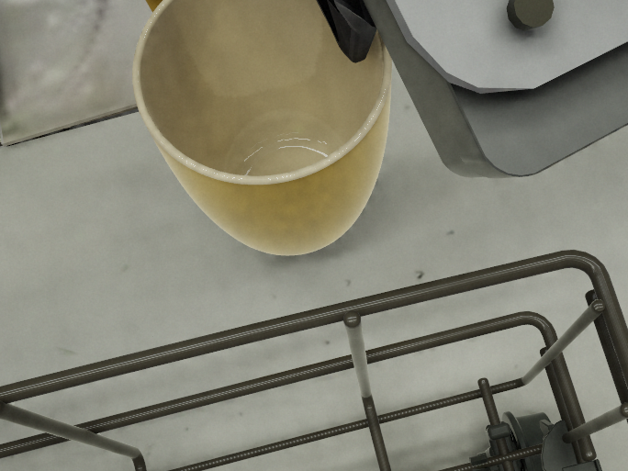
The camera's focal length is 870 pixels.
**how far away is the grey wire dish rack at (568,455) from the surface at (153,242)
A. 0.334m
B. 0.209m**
B

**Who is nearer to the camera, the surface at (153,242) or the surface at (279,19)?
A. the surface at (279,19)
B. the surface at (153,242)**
A

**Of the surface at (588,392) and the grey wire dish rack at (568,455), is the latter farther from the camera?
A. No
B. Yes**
A

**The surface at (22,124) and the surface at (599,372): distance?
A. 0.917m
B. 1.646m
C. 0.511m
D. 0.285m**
D

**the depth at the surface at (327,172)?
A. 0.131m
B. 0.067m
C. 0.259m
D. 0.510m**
C

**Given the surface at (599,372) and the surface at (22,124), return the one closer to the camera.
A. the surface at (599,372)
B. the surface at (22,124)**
A

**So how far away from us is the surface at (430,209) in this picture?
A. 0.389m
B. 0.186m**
A

